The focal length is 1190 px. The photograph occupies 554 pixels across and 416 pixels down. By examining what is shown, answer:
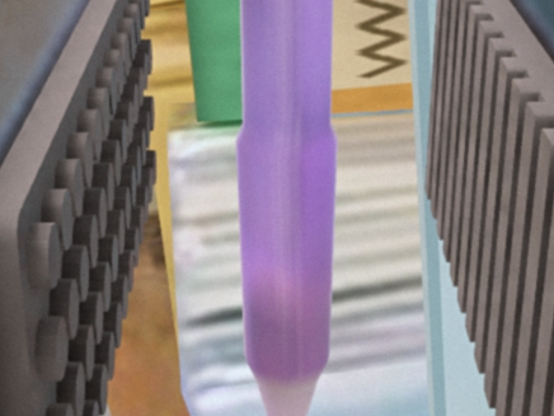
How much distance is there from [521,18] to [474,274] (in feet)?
0.059

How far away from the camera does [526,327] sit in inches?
2.62

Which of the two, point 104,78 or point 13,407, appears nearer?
point 13,407

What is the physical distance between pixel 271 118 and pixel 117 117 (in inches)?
1.68

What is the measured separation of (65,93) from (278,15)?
5.7 centimetres

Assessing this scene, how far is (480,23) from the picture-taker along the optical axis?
8.1 centimetres

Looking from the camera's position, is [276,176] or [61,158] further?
[276,176]

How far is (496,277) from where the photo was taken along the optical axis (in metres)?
0.075

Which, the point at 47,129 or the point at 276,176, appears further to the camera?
the point at 276,176

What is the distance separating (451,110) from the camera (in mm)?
95

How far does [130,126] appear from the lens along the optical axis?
0.087 metres

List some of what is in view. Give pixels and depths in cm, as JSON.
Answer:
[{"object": "purple pen", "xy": [291, 359], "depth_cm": 13.9}]

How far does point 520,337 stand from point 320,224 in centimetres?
6.5

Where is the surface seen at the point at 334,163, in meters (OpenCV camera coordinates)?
(0.006, -0.005, 0.132)

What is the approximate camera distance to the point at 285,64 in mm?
124

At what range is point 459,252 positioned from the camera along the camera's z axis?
0.299ft

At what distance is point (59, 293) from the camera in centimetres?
6.1

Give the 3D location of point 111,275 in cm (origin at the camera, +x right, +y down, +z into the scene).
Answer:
(-1.1, 0.4, 7.7)
